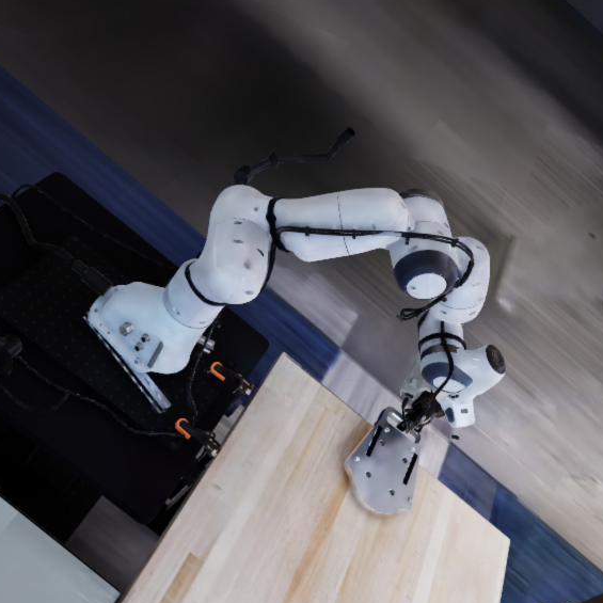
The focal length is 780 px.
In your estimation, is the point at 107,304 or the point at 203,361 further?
the point at 203,361

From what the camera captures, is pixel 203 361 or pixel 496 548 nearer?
pixel 203 361

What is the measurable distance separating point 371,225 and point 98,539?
4.350 feet

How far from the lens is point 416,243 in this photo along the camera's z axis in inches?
52.15

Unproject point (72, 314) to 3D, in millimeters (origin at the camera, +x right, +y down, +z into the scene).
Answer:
(-460, 26, 1552)

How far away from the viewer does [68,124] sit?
3134 millimetres

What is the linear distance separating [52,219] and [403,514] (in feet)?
3.401

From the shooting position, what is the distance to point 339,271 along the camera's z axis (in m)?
3.579

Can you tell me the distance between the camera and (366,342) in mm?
3367

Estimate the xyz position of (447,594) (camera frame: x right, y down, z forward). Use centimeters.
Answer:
(32.6, 65.4, 170.7)

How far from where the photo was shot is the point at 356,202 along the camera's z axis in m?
1.302

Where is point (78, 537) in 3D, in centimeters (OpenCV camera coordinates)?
(-61.1, 64.5, 209.3)

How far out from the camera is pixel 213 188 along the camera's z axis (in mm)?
3423

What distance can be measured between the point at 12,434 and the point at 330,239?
0.989 metres

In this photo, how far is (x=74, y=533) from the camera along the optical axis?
209.4 centimetres

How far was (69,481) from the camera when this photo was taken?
1.996m

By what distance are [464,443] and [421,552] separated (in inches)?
64.48

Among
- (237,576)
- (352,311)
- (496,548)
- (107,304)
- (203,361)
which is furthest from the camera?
(352,311)

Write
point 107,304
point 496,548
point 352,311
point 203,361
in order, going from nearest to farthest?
1. point 107,304
2. point 203,361
3. point 496,548
4. point 352,311

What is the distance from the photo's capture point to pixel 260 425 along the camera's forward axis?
67.10 inches

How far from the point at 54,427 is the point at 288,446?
535 mm

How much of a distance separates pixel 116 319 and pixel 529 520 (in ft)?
7.723

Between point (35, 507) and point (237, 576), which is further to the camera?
point (35, 507)
